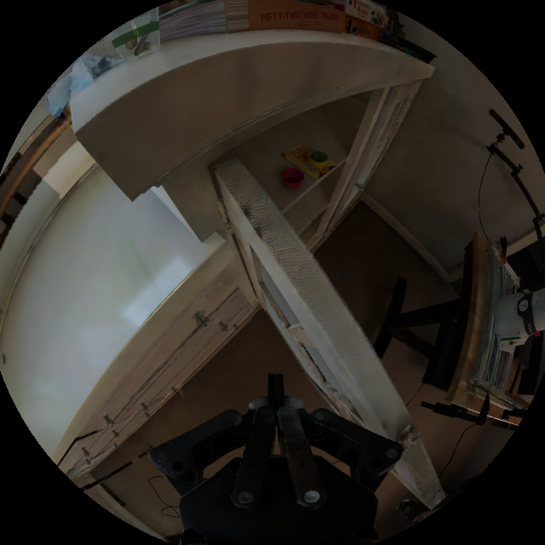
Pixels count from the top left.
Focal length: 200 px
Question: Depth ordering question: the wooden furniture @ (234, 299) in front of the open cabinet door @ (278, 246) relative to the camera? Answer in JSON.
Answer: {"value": false}

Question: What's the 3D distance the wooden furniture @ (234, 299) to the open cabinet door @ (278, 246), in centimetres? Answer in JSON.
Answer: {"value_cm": 42.1}

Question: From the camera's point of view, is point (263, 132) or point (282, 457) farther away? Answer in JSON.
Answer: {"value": "point (263, 132)"}

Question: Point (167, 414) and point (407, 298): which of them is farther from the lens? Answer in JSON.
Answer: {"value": "point (407, 298)"}

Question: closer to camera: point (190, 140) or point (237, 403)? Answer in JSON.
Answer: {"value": "point (190, 140)"}

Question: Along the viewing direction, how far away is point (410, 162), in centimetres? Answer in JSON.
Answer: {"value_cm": 79.9}

